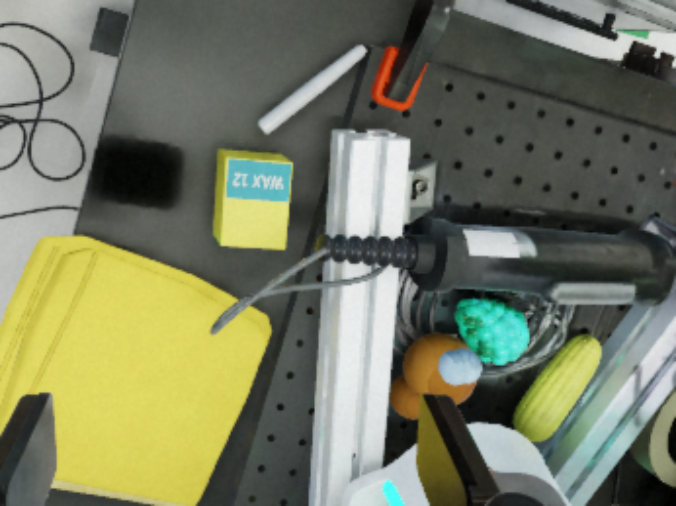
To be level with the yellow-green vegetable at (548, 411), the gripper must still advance 12.6 in.
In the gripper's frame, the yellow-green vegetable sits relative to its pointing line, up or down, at 7.9 in down.
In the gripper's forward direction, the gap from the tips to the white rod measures 12.5 in.
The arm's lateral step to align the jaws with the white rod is 2.4 in to the right.
